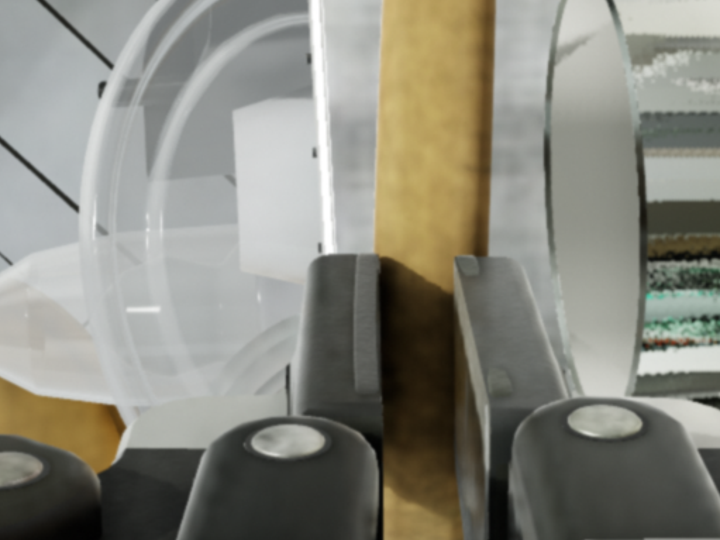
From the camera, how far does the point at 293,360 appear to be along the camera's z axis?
0.445 feet

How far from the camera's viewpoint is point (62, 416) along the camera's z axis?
605 millimetres

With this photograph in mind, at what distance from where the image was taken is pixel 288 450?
0.110 meters

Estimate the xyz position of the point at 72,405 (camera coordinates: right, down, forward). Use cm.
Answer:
(-10.3, 4.9, 61.5)

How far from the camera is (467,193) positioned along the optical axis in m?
0.153

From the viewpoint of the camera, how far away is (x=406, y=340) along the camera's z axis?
15.6cm

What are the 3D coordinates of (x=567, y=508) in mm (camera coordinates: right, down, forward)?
(12, 14, 101)

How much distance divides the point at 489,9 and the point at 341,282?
0.099ft

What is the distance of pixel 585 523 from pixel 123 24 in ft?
2.446

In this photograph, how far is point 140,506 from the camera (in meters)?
0.112

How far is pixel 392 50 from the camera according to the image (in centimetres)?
15.4

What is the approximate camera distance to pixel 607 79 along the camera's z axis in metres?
0.281

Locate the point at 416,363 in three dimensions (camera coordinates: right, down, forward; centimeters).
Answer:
(0.5, 0.9, 15.7)

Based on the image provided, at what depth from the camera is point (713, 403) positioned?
9.53 inches
